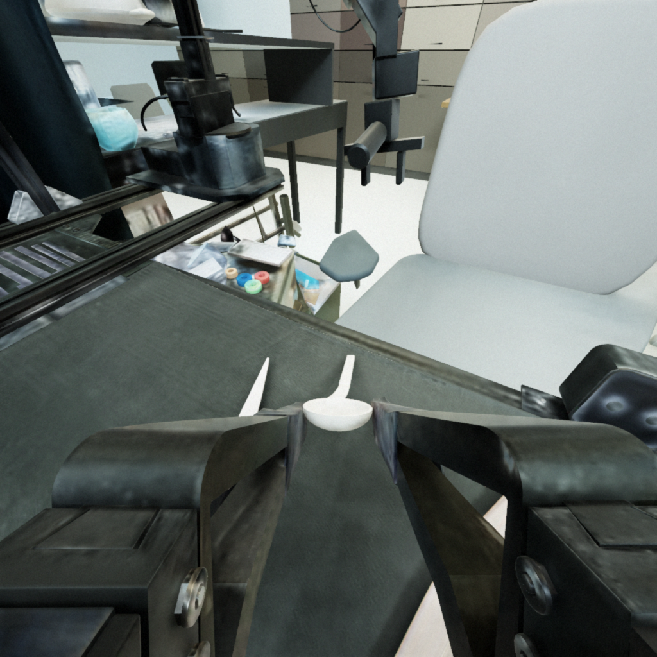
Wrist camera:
> Tell me the distance between the camera and the spoon at [344, 416]. I need it in centimetres. Digits only.
9.1
> Tell me the distance between the camera and the knife at [255, 399]. I need it in centimetres. Digits only.
17.2
> Tell me the distance between the camera and point [231, 548]. I need it in centimetres. Digits only.
6.2
> Tell me the distance between the camera and point [494, 505]. I need it in centimetres. Digits only.
12.9
> Tell me the distance between the camera and point [502, 525]. I need it in centimetres. Digits only.
12.3
> Tell me the distance between the camera and point [157, 378]. I need it in centimetres. Digits only.
19.2
> Estimate depth: point [421, 648]. I need it in centimetres. Digits only.
9.8
> Which has the lower depth value, point [473, 516] or point [199, 160]?
point [473, 516]
